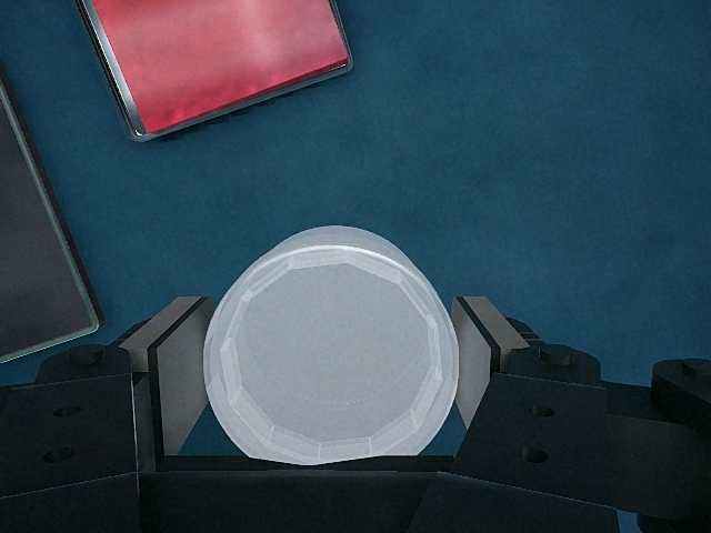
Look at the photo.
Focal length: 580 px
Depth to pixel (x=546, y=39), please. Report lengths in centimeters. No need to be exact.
Approximately 18 cm
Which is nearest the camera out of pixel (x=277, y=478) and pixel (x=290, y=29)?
Pixel (x=277, y=478)
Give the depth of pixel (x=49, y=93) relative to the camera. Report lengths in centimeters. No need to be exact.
Approximately 19 cm
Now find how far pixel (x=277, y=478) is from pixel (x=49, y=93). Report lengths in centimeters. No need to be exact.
Approximately 18 cm
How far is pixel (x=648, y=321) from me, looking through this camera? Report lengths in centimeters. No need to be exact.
Approximately 20 cm
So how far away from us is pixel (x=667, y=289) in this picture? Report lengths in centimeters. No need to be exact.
Approximately 20 cm
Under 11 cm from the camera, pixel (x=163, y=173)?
No
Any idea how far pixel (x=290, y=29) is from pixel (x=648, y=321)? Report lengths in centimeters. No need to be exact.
Approximately 15 cm
